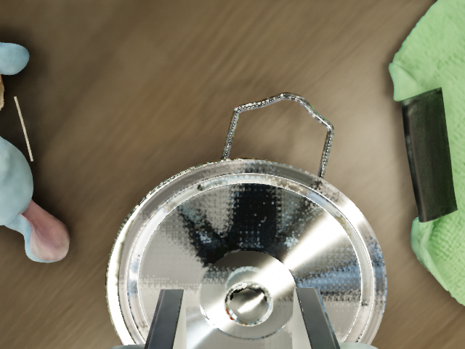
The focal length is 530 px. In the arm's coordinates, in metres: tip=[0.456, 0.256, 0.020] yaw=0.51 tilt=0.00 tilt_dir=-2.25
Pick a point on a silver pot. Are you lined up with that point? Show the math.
Silver pot: at (123, 234)
Going straight down, the gripper lands at: (240, 292)
Gap right in the image ≈ -0.041 m
Gap up in the image ≈ 0.017 m
Image right, in the arm's axes = (cos(yaw), sin(yaw)) = (cos(0.51), sin(0.51)) = (0.873, 0.488)
Image up, in the arm's axes = (-sin(yaw), cos(yaw)) = (-0.488, 0.873)
Move = gap right × image right + gap up × image up = -0.041 × (0.873, 0.488) + 0.017 × (-0.488, 0.873) = (-0.044, -0.005) m
New position = tip + move = (0.456, 0.256) + (-0.044, -0.005) = (0.412, 0.251) m
Distance to move = √((-0.044)² + (-0.005)²) = 0.044 m
Lined up (within 0.02 m)? 0.044 ≥ 0.02, so no
